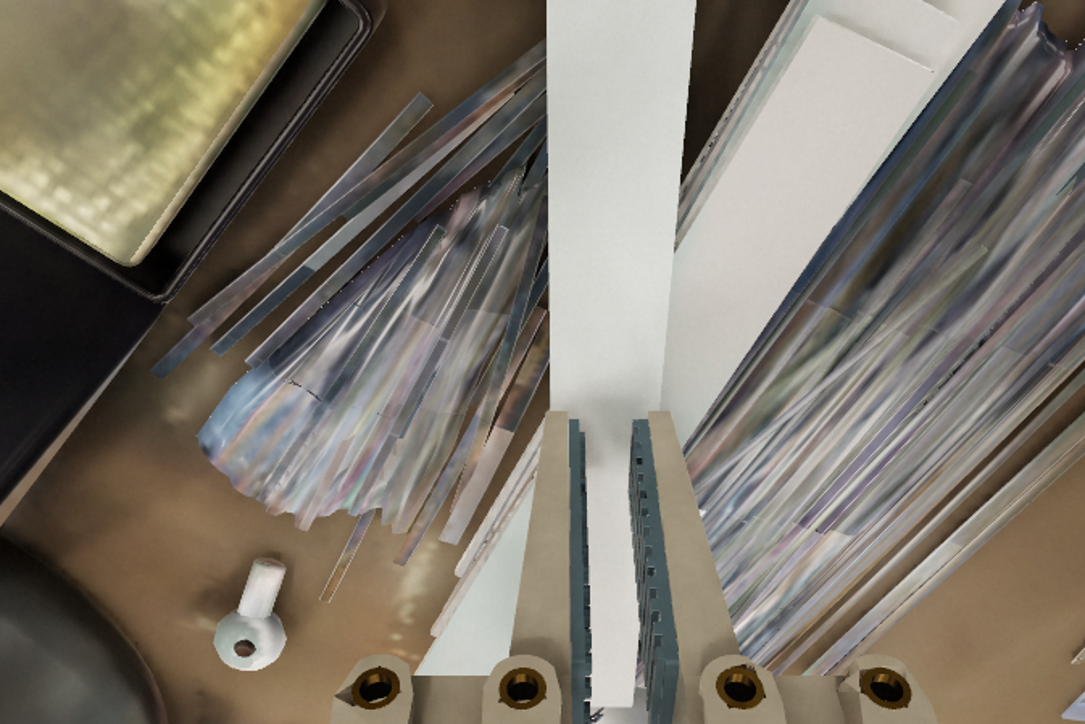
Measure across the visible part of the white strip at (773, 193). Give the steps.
Physical span ≈ 6.2 cm
Endpoints: (664, 356), (876, 43)
Span in the image = √((876 − 664)² + (356 − 43)²) = 378 px
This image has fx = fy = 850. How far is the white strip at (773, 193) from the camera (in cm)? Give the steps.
Depth = focal length × physical span ÷ span in the image = 850 × 6.2 ÷ 378 = 13.9 cm
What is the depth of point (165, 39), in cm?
12.5
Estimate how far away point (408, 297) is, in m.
0.158
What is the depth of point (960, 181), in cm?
14.7
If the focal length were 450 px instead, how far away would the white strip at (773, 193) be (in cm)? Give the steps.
Depth = focal length × physical span ÷ span in the image = 450 × 6.2 ÷ 378 = 7.4 cm
